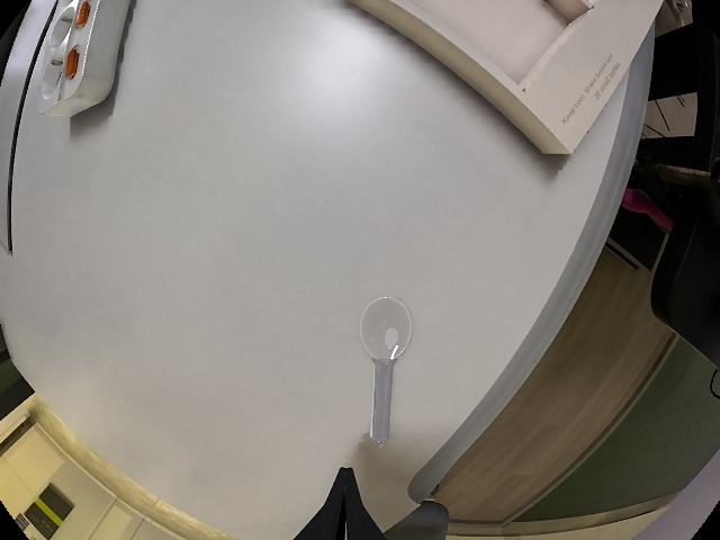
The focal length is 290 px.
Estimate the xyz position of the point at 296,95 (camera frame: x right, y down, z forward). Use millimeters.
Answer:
(-33, -92, 133)

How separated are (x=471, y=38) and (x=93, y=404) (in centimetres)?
51.1

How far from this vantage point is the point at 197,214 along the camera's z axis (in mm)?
156

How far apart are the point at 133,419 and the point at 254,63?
1.164 feet

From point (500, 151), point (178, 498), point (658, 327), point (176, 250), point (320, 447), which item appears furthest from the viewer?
point (658, 327)

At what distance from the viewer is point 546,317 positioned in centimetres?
15.7

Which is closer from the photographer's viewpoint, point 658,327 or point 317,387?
point 317,387

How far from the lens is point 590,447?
1084mm

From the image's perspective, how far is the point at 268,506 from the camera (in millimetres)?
246

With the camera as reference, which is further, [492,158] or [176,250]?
[176,250]

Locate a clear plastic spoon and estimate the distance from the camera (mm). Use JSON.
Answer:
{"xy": [381, 314], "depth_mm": 162}

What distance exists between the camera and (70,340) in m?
0.21

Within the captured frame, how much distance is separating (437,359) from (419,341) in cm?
1.8

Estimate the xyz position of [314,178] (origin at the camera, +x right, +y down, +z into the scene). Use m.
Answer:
(-0.023, -0.047, 0.145)

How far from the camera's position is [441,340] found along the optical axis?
16.5cm

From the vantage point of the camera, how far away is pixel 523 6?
10.1 cm

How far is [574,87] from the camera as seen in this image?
0.09m

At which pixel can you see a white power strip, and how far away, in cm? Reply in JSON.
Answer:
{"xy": [96, 83], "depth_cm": 11.4}

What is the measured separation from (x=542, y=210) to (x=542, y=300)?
0.177 ft
